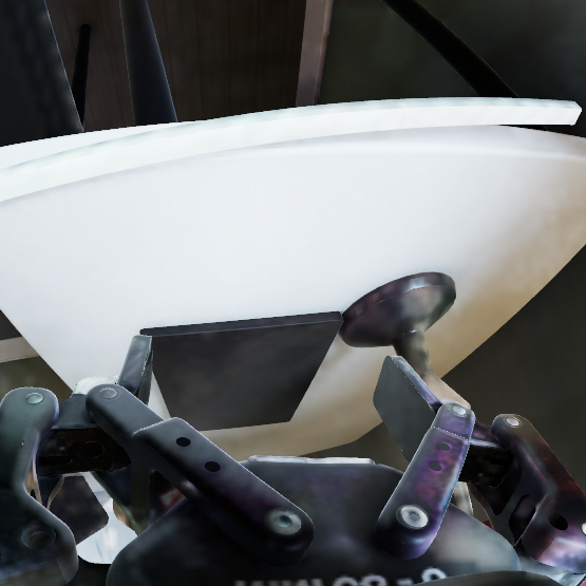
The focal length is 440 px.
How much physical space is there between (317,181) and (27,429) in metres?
0.139

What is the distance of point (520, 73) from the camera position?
1.155ft

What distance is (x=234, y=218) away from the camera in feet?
0.593

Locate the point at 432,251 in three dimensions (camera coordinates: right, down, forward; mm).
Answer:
(84, -25, 258)

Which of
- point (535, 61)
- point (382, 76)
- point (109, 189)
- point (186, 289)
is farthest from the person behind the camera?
point (382, 76)

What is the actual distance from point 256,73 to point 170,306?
75.8 centimetres

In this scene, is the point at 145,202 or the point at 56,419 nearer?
the point at 56,419

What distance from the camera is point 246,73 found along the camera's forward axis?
0.826 m

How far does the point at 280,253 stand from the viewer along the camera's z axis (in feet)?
0.703

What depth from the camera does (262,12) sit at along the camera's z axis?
714 millimetres

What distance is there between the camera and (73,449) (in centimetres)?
9.5

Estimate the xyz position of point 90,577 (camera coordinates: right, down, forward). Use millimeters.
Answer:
(-33, 50, 60)

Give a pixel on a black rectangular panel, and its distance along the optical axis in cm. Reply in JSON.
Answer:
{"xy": [258, 371], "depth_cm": 33.1}

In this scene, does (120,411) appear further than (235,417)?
No

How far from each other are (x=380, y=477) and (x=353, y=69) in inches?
27.84

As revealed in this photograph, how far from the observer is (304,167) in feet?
0.547

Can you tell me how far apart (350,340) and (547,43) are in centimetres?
31.3

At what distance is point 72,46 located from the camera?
2.095ft
